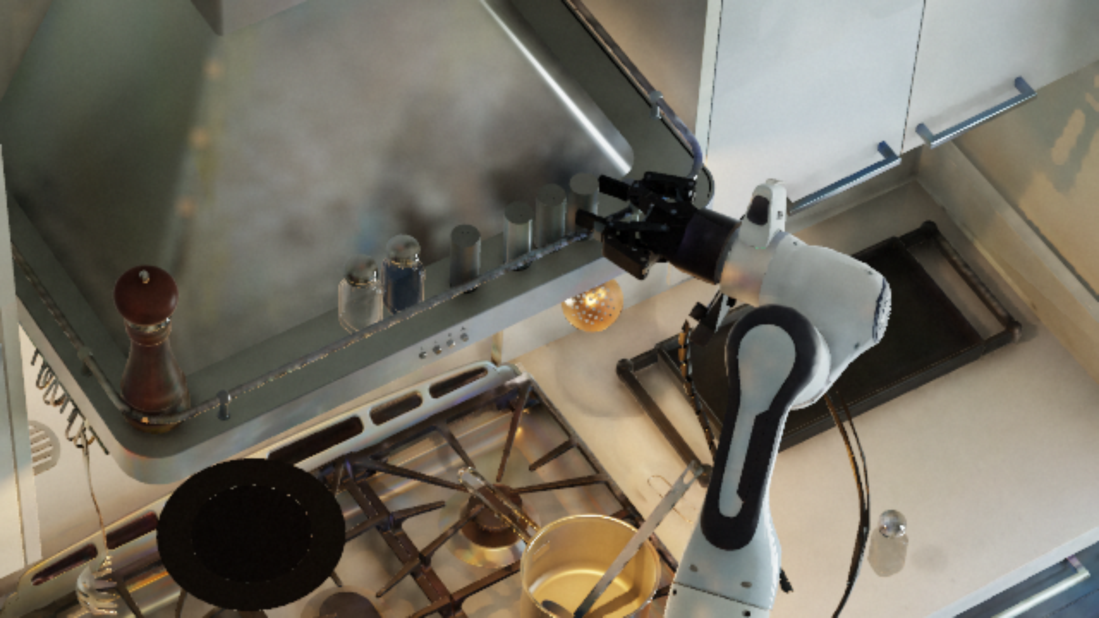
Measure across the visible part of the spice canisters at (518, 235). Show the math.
Actual span ≈ 6.2 cm
Opposite edges: (518, 201), (518, 255)
Apparent span = 255 − 201 = 54 px
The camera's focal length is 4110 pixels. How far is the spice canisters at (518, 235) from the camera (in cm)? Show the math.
Depth = focal length × actual span / apparent span = 4110 × 6.2 / 54 = 471.9 cm
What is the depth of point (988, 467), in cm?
536.6
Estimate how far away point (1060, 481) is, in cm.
535.6
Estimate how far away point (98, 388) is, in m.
4.39
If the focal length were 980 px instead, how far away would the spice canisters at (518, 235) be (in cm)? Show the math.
Depth = focal length × actual span / apparent span = 980 × 6.2 / 54 = 112.5 cm
